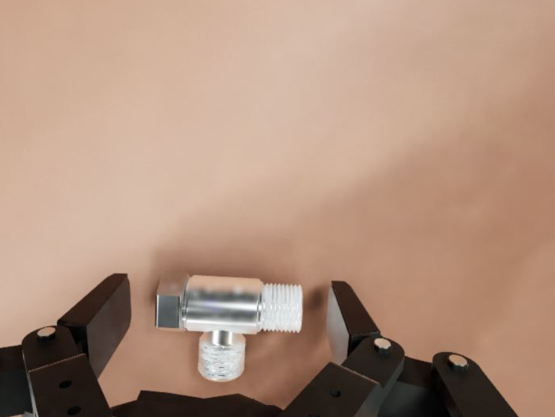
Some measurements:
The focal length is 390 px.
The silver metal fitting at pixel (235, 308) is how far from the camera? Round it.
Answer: 6 inches
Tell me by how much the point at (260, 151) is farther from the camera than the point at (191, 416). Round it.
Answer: 3 inches
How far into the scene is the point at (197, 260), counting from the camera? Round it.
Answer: 7 inches
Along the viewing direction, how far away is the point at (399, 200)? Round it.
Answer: 7 inches
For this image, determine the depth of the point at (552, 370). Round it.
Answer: 7 inches
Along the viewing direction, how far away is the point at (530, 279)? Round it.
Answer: 7 inches
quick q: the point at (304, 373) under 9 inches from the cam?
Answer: Yes
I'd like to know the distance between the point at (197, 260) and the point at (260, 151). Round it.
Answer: 2 inches
